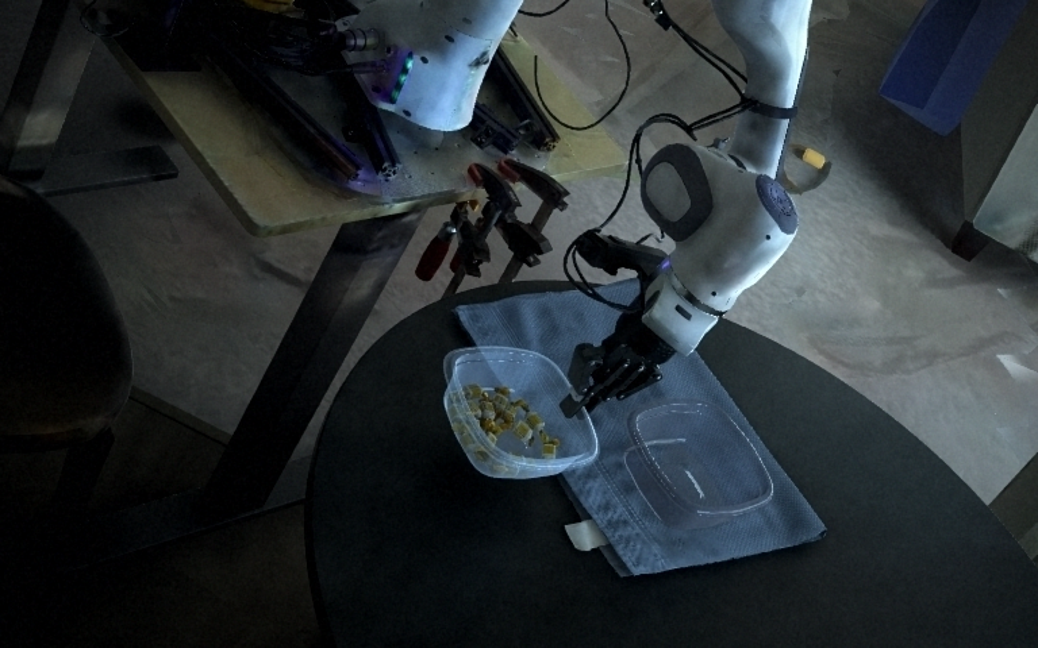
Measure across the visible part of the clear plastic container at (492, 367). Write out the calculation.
Physical size ~ 16.1 cm
Edges: (502, 345), (535, 477)
Apparent size = sqrt((535 - 502)**2 + (477 - 345)**2) = 136 px
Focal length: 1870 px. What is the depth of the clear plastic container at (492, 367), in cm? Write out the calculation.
Depth = focal length * physical size / apparent size = 1870 * 16.1 / 136 = 221.4 cm
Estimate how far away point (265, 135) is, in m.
2.324
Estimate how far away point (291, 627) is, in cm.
280.3
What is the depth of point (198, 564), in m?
2.809
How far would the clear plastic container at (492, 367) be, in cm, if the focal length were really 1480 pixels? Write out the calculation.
Depth = focal length * physical size / apparent size = 1480 * 16.1 / 136 = 175.2 cm
